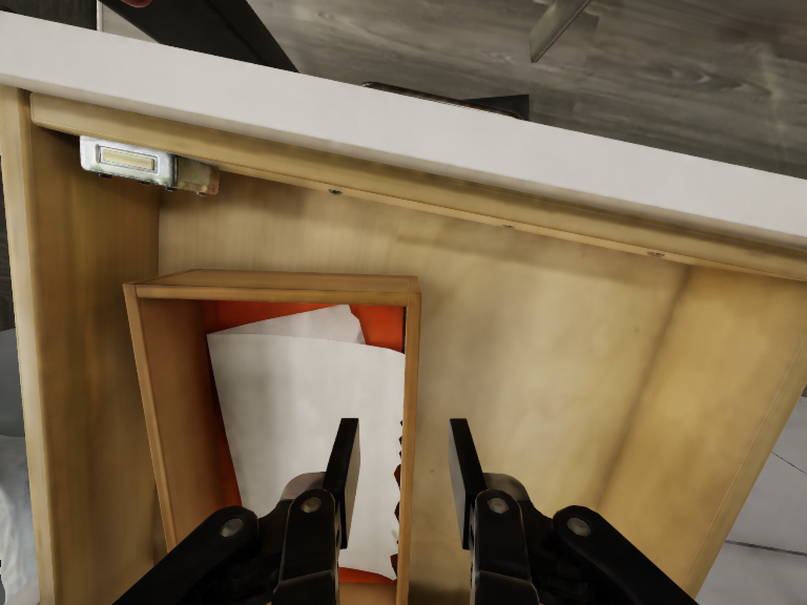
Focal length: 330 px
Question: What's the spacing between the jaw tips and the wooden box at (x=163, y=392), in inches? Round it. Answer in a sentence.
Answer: From the fingertips, the distance to the wooden box at (x=163, y=392) comes to 6 in.

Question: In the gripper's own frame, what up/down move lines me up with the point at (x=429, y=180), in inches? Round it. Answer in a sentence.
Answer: The up/down move of the end effector in its own frame that lines it up with the point at (x=429, y=180) is 4 in up.

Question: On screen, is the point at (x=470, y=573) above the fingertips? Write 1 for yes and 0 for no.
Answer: 0.

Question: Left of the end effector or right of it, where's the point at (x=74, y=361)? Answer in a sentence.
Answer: Relative to the end effector, the point at (x=74, y=361) falls on the left.

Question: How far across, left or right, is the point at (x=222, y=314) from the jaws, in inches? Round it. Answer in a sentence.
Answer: Measured left/right from the fingertips, the point at (x=222, y=314) sits 5 in left.

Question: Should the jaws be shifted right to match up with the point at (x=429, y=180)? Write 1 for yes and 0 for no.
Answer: 1

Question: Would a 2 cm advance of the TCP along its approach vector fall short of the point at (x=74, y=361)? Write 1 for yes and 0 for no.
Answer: 1

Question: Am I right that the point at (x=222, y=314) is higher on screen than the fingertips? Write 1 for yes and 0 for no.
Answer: 1.

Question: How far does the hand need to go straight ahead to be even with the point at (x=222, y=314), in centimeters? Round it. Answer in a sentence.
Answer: Along the gripper's pointing direction, the point at (x=222, y=314) lies ahead of the fingertips by 10 cm.

